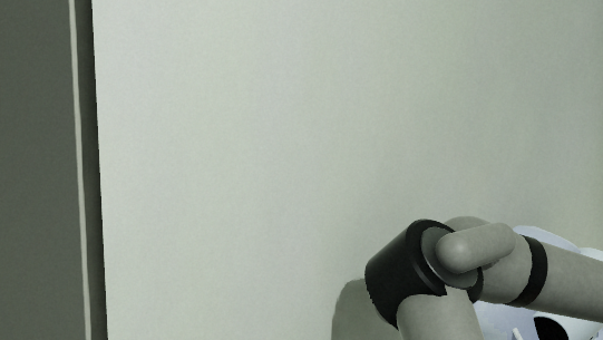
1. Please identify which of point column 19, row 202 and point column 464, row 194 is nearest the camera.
Should be point column 19, row 202.
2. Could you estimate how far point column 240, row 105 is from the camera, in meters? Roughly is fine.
The depth is 3.7 m.
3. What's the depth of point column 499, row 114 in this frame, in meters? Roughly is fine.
The depth is 4.2 m.
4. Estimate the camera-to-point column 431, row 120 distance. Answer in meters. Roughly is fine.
Around 4.1 m.
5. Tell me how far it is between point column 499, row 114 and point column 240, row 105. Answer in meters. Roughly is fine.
Close to 0.6 m.
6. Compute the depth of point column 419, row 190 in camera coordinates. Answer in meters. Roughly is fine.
Around 4.1 m.
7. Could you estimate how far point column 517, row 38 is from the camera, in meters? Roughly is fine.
It's roughly 4.2 m from the lens.
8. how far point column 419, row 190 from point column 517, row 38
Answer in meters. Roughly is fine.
Looks like 0.2 m.
